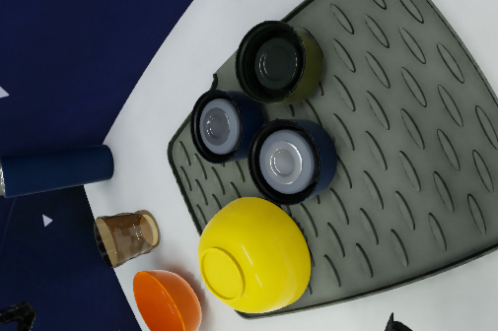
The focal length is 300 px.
### How much jaw opening does the navy lid located at (304, 164) require?
The width of the navy lid located at (304, 164) is 0.071 metres.

### Next: the olive lid located at (272, 57) or the navy thermos located at (95, 158), which is closer to the camera?
Of the olive lid located at (272, 57) and the navy thermos located at (95, 158), nearest the camera position is the olive lid.

### Find which of the orange bowl located at (164, 314) and the yellow bowl located at (247, 268) lies farther from the camera.
Between the orange bowl located at (164, 314) and the yellow bowl located at (247, 268), the one lying at greater depth is the orange bowl.

### nearer the camera? the amber drinking glass located at (119, 247) or the navy lid located at (304, 164)
Of the amber drinking glass located at (119, 247) and the navy lid located at (304, 164), the one in front from the camera's view is the navy lid.

